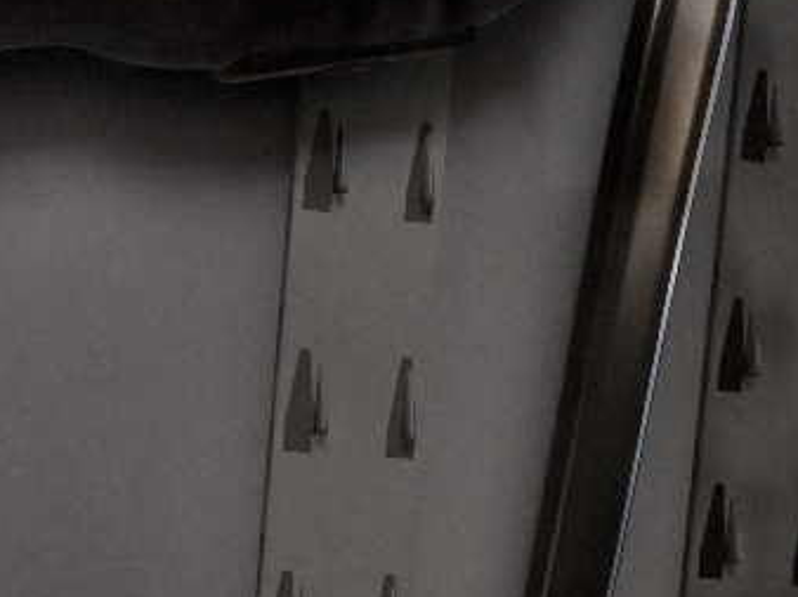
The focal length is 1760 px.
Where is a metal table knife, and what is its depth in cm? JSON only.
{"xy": [631, 194], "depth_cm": 20.9}
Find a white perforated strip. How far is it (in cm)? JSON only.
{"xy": [376, 407], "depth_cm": 20.2}
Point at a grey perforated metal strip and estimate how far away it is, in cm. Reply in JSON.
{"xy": [749, 527], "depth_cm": 21.8}
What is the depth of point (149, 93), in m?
0.197
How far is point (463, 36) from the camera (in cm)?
18.9
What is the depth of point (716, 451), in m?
0.216
